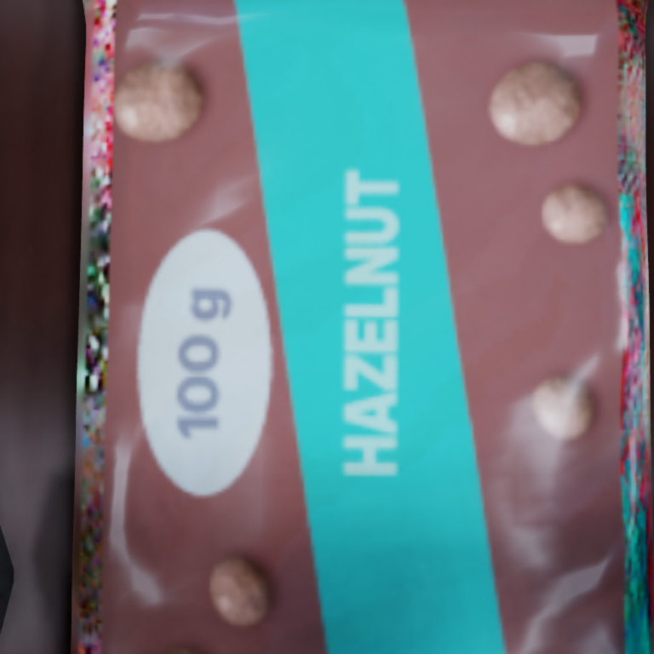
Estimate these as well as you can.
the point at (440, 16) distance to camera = 110 mm
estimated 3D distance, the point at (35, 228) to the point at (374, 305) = 58 mm
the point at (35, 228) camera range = 122 mm
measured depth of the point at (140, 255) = 107 mm
